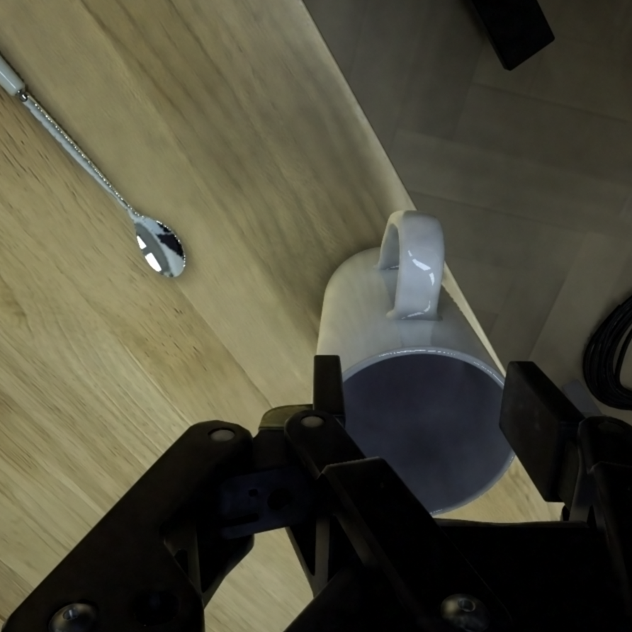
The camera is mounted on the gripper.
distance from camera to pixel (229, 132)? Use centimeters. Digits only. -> 30.4
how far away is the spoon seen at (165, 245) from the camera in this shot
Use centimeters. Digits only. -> 32.7
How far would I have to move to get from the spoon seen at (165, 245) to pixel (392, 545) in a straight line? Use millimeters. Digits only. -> 272
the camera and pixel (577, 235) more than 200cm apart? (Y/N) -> N.
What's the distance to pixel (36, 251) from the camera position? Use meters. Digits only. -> 0.333
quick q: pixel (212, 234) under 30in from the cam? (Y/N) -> Y.
